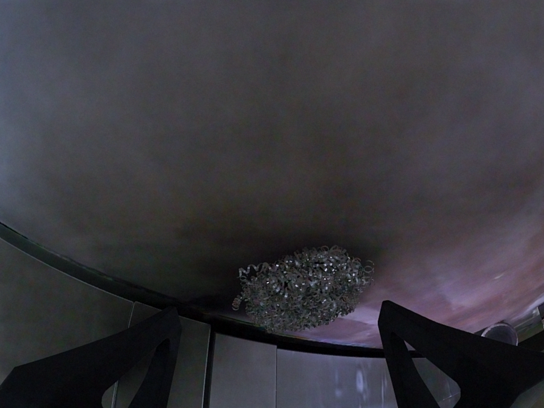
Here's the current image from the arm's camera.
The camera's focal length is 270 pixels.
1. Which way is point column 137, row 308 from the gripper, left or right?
left
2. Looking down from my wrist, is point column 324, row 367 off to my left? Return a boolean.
False
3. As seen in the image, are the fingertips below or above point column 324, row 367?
Above
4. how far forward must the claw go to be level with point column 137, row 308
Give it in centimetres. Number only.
1.6
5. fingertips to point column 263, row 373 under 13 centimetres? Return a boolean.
True
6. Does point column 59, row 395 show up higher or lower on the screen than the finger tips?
Lower
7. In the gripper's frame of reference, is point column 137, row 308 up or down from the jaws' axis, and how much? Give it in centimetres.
down 1.4
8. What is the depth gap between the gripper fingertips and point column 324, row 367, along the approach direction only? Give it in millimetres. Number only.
54
